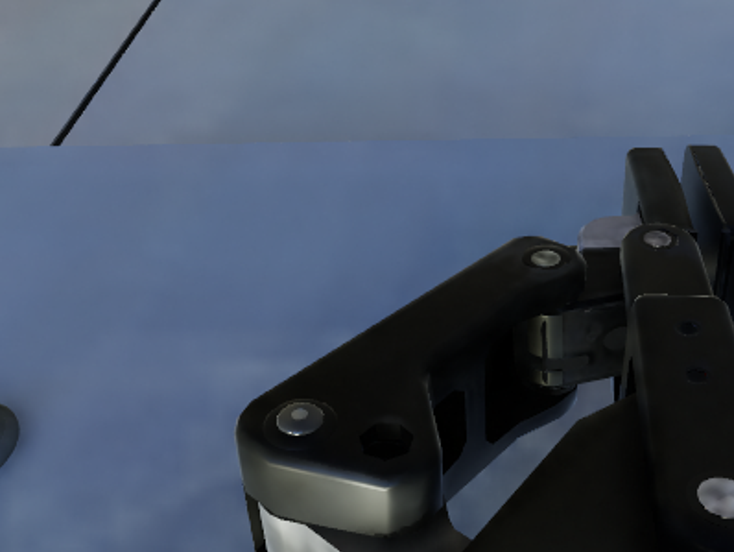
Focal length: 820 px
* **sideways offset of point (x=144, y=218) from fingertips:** left 0.14 metres
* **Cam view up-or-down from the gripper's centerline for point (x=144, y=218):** down
